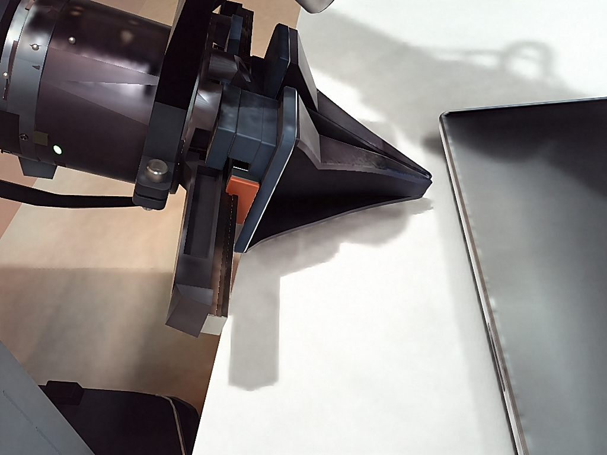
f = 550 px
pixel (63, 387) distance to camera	85.3 centimeters.
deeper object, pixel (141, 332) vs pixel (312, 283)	Pixel (141, 332).
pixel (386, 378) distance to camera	19.4 centimeters.
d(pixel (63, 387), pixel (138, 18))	80.7 centimeters.
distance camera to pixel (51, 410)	66.4 centimeters.
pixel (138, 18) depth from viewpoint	18.5 centimeters.
